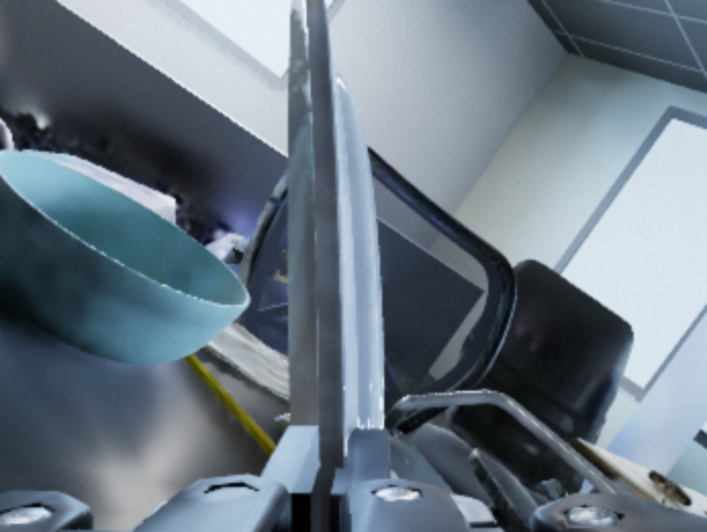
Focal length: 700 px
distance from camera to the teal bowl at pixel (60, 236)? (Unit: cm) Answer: 35.1 cm
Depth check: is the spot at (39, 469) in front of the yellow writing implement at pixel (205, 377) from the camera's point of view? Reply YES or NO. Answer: YES
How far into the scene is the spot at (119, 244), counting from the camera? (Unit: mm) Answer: 511 mm
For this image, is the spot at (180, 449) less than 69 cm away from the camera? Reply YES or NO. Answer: YES
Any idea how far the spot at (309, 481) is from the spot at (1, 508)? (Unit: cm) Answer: 3.3 cm
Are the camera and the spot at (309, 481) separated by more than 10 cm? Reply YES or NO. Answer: NO
